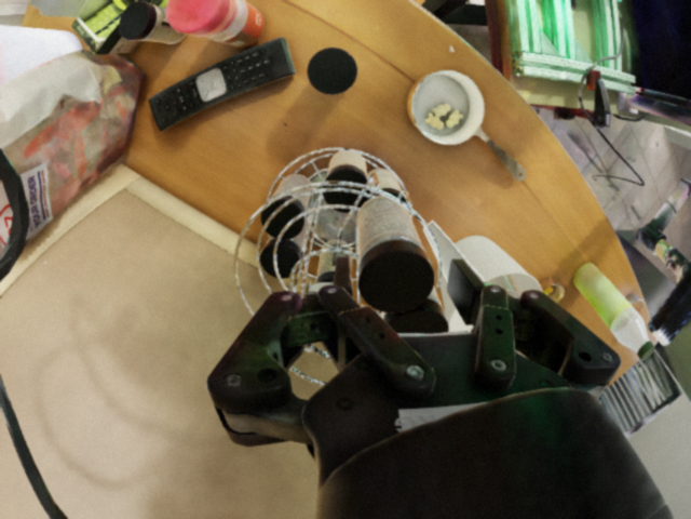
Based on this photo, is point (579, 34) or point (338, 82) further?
point (579, 34)

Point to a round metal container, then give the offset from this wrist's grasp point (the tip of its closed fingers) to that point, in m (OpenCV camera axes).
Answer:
(442, 88), offset (0.084, -0.210, 0.132)

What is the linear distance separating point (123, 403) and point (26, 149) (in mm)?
236

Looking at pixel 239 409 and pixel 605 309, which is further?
pixel 605 309

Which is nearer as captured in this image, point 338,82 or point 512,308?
point 512,308

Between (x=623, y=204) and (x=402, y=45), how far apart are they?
6.140 feet

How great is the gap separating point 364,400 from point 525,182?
0.41 meters

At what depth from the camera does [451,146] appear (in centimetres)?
34.6

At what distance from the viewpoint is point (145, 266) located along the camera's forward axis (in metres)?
0.28

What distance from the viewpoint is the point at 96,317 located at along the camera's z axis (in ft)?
0.69

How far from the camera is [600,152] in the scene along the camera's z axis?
1.11m

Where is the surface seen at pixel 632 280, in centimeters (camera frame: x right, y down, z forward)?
(63.7, 4.7, 45.4)

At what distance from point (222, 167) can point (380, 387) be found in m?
0.37

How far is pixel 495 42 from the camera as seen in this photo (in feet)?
1.29

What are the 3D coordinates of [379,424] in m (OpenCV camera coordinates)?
(0.008, 0.040, 0.065)

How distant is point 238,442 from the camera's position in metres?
0.08

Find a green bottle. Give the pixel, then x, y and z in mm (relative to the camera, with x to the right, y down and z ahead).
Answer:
[613, 301], at (430, 67, 345)

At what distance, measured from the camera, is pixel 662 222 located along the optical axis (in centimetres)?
24.8

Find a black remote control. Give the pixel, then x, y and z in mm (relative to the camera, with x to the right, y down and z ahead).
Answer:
[238, 70], at (-120, -211, 278)

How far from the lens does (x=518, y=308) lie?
118 millimetres
